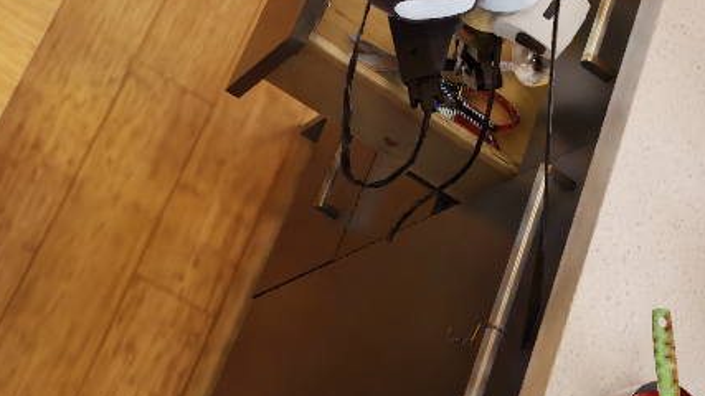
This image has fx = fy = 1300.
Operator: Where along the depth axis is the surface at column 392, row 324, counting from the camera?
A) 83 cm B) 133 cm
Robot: B
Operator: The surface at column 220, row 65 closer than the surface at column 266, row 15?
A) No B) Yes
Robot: A
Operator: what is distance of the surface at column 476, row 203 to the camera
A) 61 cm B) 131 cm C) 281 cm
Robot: B
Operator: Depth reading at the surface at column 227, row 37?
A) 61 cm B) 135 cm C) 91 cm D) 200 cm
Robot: D
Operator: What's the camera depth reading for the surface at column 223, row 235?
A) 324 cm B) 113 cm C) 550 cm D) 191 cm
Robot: D
